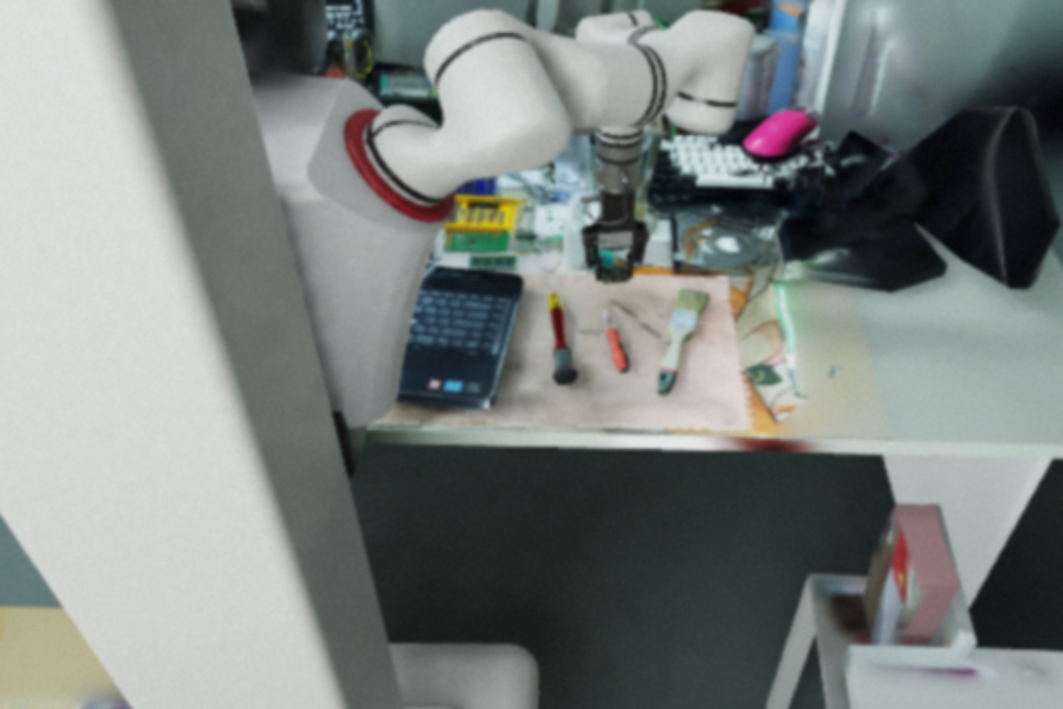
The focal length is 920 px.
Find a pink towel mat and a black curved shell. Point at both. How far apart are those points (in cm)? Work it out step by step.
Pink towel mat: at (541, 400), depth ~ 114.9 cm
Black curved shell: at (967, 183), depth ~ 139.5 cm
Difference across the image ~ 69.8 cm
Depth difference = 139.5 - 114.9 = 24.6 cm
Distance = sqrt(difference across the image**2 + depth difference**2) = sqrt(69.8**2 + 24.6**2) = 74.0 cm
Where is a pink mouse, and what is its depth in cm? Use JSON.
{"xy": [758, 142], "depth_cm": 143.3}
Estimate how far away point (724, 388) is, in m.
1.180
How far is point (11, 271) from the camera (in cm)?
48.8
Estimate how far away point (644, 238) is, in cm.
122.7
